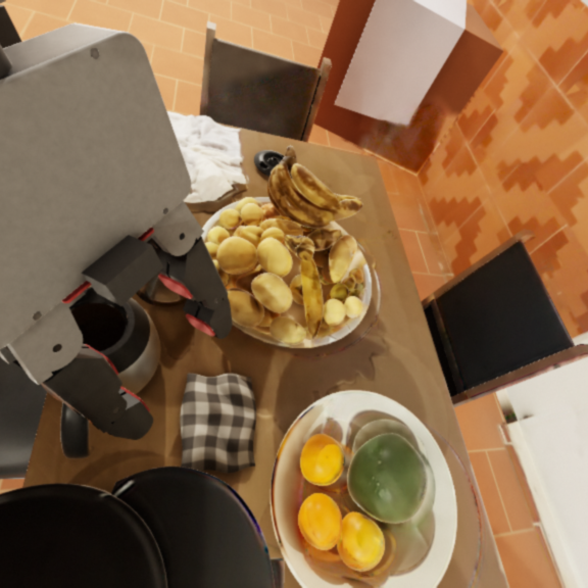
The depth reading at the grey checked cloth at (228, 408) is 51 cm.
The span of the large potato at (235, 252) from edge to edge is 6 cm.
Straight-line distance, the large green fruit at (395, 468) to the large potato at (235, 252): 37 cm.
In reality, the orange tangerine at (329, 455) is 6 cm wide.
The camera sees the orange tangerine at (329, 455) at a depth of 49 cm.
